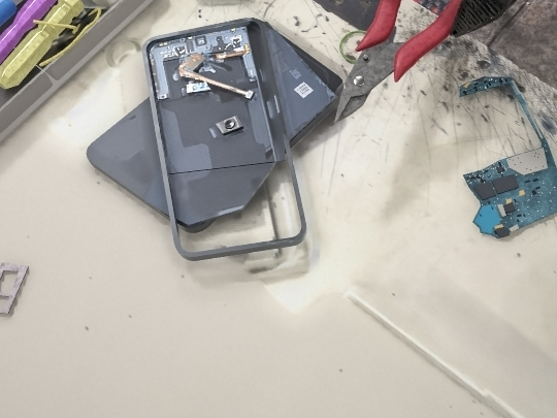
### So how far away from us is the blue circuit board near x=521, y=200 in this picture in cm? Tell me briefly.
Roughly 60.1 cm.

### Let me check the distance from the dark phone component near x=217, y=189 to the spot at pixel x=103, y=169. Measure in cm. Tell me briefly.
Close to 7.9 cm.

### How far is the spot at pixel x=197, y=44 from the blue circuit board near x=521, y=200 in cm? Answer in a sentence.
My estimate is 24.5 cm.

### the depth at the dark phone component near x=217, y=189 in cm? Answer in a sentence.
It's roughly 61.8 cm from the lens.

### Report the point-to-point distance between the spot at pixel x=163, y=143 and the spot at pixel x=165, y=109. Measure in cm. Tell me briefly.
Around 2.6 cm.

